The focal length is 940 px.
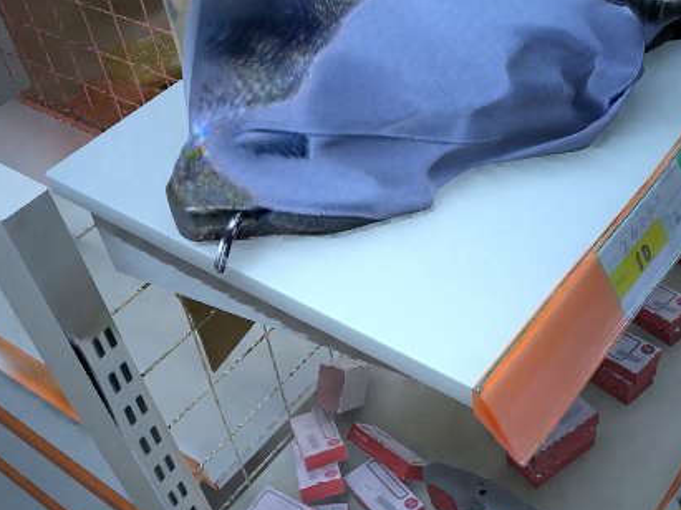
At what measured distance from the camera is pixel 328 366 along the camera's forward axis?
2.627ft

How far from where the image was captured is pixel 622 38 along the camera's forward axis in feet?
1.463

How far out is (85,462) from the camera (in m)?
1.257

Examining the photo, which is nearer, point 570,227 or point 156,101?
point 570,227

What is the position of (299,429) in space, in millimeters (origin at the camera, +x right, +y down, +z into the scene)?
(-35, 149, 797)

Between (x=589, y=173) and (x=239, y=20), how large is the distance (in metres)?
0.180

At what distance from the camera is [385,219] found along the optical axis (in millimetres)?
445

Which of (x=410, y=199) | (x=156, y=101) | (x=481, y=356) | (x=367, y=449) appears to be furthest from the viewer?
(x=367, y=449)

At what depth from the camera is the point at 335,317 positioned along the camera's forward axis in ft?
1.334

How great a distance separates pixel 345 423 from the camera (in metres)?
0.832

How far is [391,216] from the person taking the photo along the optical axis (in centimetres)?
44.4

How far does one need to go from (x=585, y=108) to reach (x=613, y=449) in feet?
1.307

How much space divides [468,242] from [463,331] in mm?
55

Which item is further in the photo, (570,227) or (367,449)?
(367,449)

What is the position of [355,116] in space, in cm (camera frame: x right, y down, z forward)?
(0.7, -6.3, 42.9)

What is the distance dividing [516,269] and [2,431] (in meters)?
1.470

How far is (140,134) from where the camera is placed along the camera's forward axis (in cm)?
53.4

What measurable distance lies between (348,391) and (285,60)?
1.441ft

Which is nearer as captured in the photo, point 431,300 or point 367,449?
point 431,300

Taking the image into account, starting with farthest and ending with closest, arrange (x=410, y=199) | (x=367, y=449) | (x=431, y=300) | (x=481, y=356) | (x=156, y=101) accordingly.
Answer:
1. (x=367, y=449)
2. (x=156, y=101)
3. (x=410, y=199)
4. (x=431, y=300)
5. (x=481, y=356)

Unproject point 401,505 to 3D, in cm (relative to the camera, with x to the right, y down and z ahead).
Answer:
(4.9, 19.9, 74.1)

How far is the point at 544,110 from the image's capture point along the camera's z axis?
44.8cm

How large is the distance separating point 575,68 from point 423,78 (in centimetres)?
7.8
